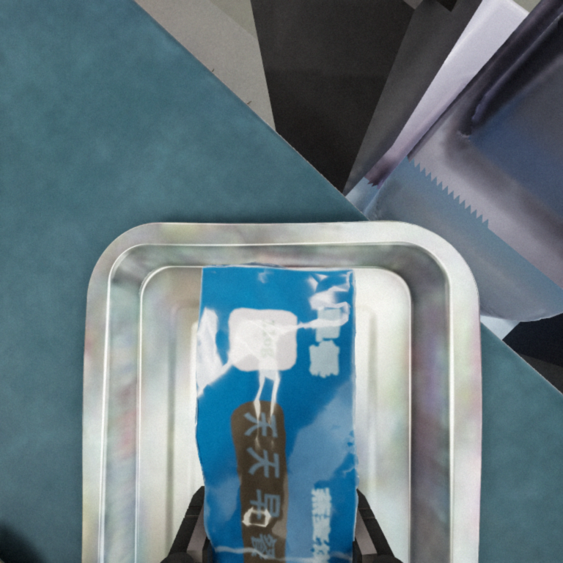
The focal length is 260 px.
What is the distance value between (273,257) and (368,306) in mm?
54

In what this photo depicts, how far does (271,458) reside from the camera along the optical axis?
0.280ft

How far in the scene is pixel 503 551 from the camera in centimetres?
12.5

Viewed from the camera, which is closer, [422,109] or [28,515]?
[28,515]

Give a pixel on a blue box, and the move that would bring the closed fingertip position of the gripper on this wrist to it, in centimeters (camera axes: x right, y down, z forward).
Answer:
[300, 494], offset (0.7, -2.6, -3.0)

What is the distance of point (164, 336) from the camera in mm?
140

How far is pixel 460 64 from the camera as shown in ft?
1.533

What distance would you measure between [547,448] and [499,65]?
11.64 inches

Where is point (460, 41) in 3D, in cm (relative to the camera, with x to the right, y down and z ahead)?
(32.3, -43.3, 46.6)

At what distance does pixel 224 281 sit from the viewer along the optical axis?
85mm

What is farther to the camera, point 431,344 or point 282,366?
point 431,344

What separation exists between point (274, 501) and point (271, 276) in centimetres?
7.4

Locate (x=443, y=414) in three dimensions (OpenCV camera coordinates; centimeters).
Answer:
(7.1, 5.8, 11.3)

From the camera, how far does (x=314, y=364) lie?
0.277 feet

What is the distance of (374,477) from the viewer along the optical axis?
0.129 meters

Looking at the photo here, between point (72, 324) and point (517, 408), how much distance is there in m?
0.237

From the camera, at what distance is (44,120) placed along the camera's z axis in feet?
0.495
